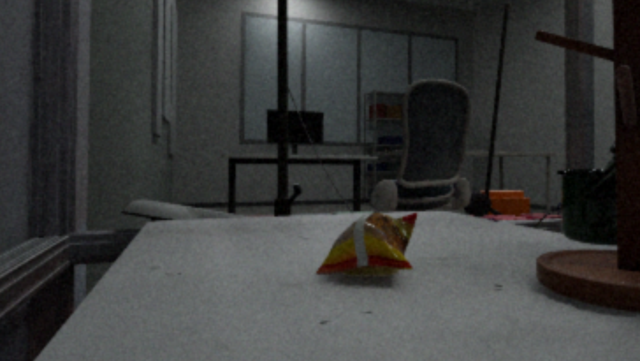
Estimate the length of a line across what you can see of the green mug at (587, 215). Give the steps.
Physical span ~ 7.9 cm
Edge pixels: (587, 169), (587, 242)
Apparent span = 242 - 169 = 73 px
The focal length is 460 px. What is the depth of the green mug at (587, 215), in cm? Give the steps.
Depth = focal length * physical span / apparent span = 460 * 7.9 / 73 = 49.8 cm
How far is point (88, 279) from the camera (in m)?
1.37
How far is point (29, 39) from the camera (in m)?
0.86
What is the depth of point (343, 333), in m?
0.28
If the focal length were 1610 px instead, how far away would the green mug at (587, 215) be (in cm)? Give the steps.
Depth = focal length * physical span / apparent span = 1610 * 7.9 / 73 = 174.2 cm
